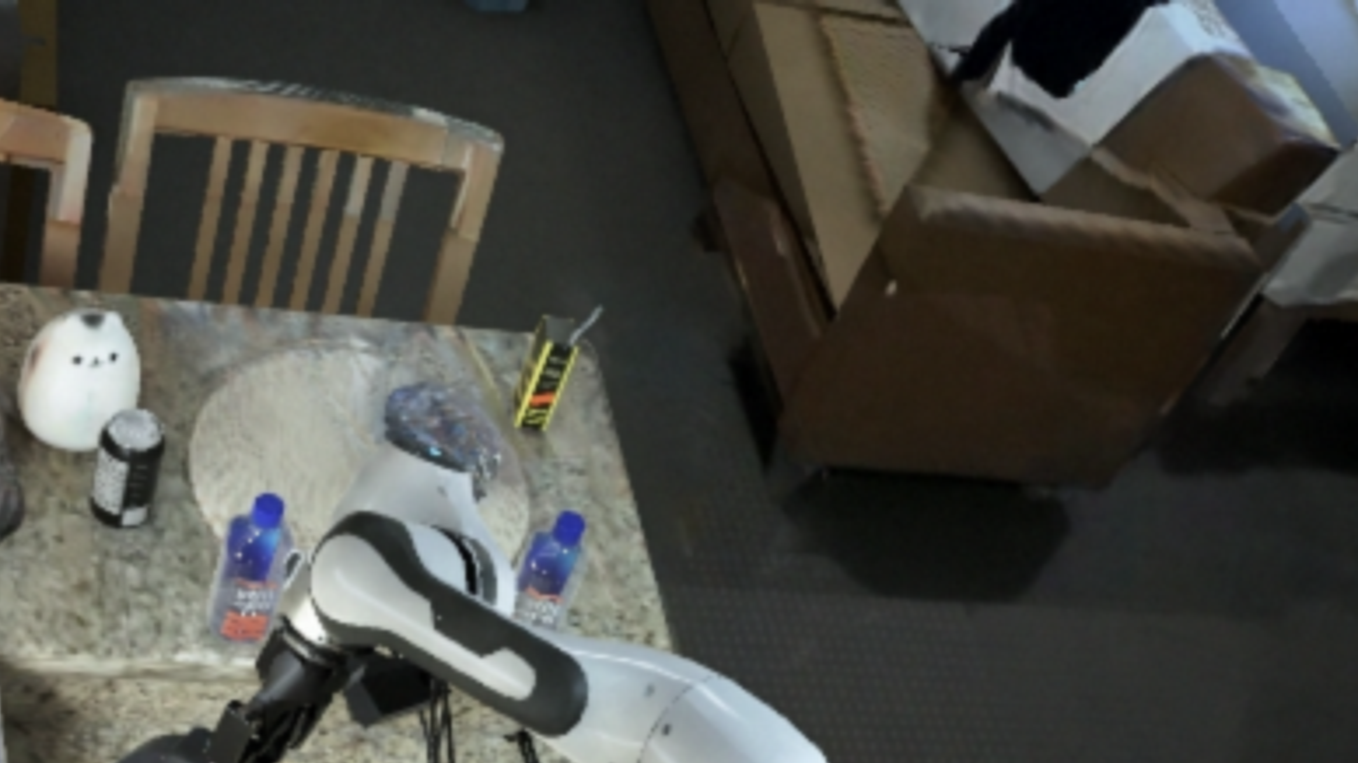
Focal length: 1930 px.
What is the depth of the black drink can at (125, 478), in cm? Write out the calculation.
True span: about 12.5 cm
Edge pixels: (117, 528), (138, 410)
Span in the image = sqrt((138 - 117)^2 + (528 - 410)^2) = 120 px
Distance = focal length * true span / span in the image = 1930 * 12.5 / 120 = 201.0 cm
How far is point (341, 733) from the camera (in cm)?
201.8
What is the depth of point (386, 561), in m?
1.406
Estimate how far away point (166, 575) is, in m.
1.940
